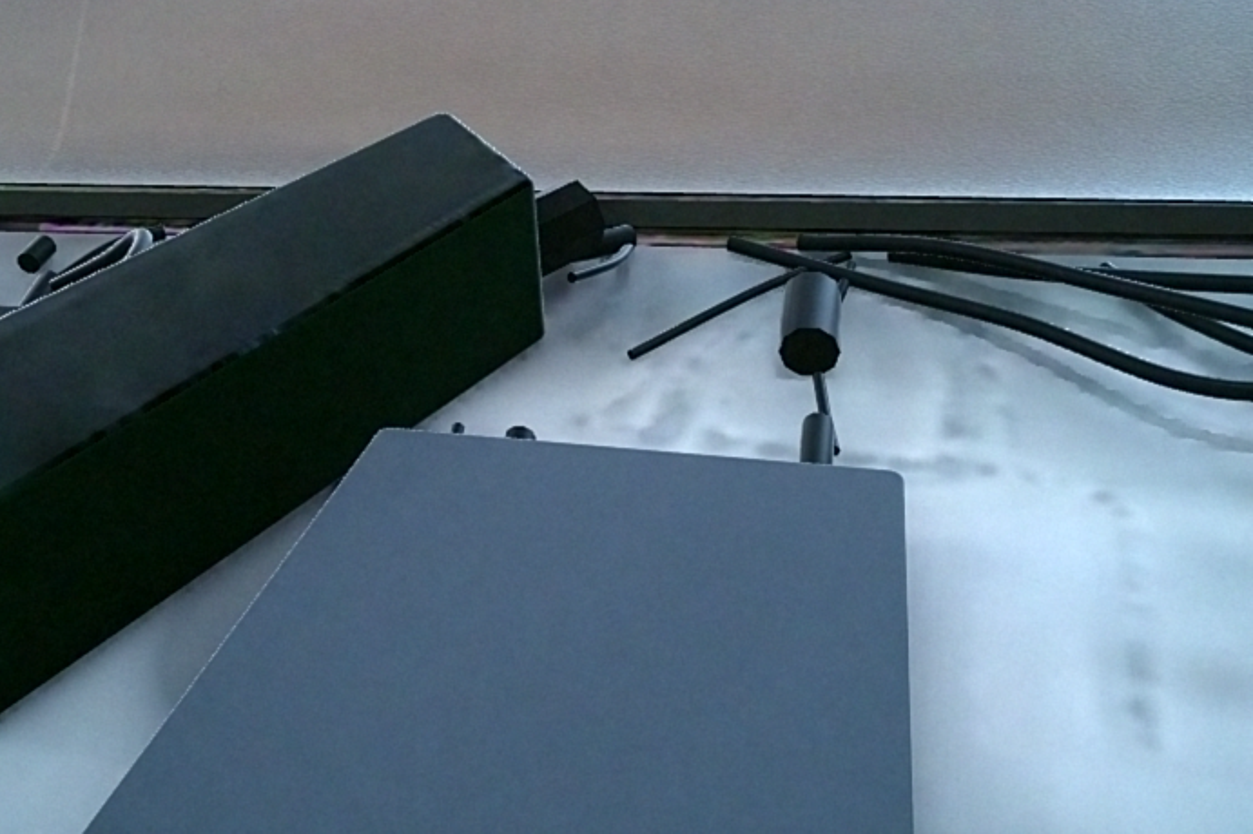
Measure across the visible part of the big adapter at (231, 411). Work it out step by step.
Physical size ~ 8.1 cm
Opposite edges: (125, 259), (297, 507)
Size in the image = sqrt((297 - 125)**2 + (507 - 259)**2) = 302 px
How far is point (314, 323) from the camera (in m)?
0.391
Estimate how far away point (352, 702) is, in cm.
31.0
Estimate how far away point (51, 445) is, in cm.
35.2
